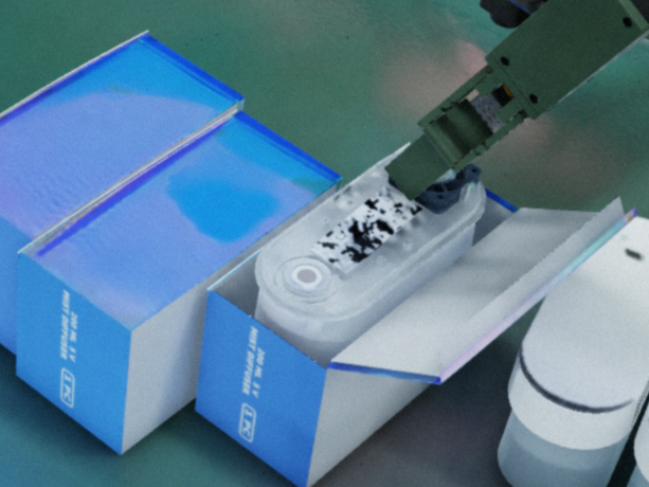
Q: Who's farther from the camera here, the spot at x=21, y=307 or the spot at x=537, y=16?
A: The spot at x=21, y=307.
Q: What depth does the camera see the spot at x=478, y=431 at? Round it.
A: 46 inches.
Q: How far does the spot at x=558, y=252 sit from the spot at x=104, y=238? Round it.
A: 10 inches.
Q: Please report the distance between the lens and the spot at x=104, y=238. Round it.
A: 43 inches.
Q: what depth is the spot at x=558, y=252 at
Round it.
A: 42 inches.
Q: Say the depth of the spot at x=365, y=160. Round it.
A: 52 inches.
